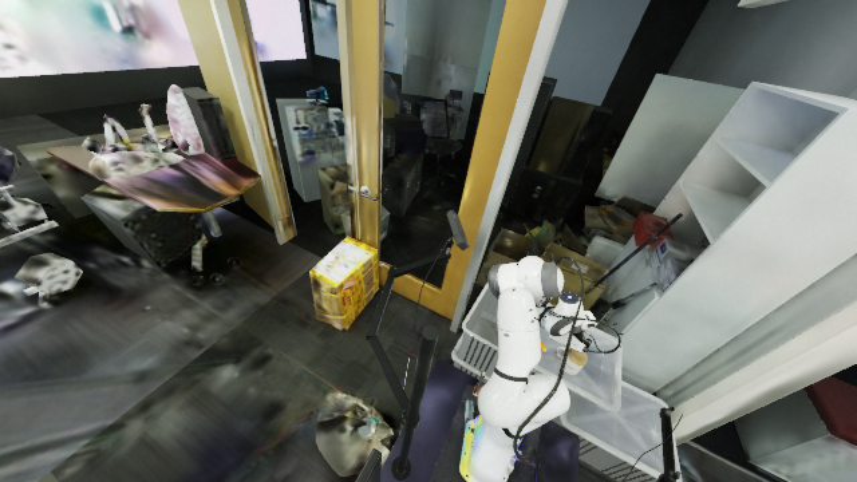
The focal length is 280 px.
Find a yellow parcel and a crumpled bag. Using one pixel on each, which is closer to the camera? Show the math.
Yellow parcel: at (335, 284), depth: about 184.3 cm
Crumpled bag: at (338, 442), depth: about 151.2 cm
Comparison: 151.2 < 184.3
Answer: crumpled bag
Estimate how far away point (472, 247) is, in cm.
178.5
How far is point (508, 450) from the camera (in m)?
0.859
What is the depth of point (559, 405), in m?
0.727
